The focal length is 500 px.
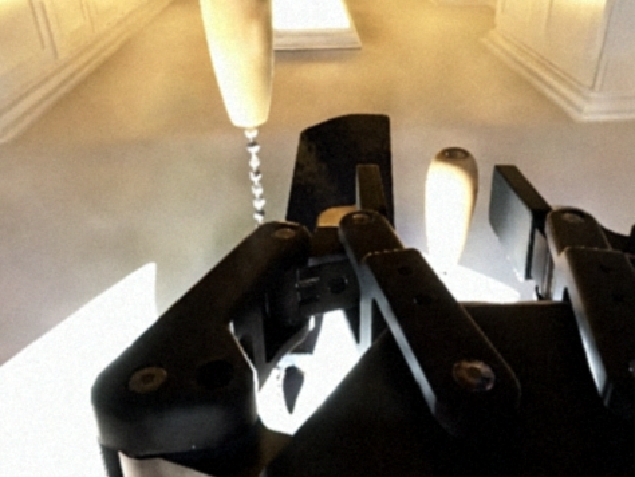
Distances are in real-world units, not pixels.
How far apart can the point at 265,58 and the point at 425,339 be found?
0.235 feet

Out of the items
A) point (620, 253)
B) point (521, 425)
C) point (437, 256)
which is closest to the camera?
point (521, 425)

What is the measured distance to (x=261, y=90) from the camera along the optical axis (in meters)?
0.117

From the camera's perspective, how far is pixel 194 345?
88 mm

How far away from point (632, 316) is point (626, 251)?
0.140 ft

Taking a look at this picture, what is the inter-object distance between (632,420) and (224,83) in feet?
0.327

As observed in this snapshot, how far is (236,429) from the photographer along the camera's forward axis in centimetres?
8.1

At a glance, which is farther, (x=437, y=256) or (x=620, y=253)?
(x=437, y=256)

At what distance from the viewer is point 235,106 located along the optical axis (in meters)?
0.119

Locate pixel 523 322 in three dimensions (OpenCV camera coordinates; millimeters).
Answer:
(38, 15, 93)

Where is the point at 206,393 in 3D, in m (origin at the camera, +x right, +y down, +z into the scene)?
(-0.015, 0.021, 0.079)

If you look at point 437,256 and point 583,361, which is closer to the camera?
point 583,361

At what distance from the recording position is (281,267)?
112 millimetres

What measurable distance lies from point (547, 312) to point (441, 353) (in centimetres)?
3.1

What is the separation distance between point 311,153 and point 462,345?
67.6cm

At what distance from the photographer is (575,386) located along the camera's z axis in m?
0.080

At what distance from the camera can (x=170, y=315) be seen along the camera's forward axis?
9.4 centimetres

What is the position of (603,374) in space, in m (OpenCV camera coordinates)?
(0.042, 0.019, 0.075)

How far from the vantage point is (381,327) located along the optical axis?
10.5 cm

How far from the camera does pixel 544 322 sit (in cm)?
9.3

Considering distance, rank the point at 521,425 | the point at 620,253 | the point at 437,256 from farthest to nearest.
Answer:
the point at 437,256 > the point at 620,253 > the point at 521,425

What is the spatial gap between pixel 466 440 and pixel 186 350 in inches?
1.75
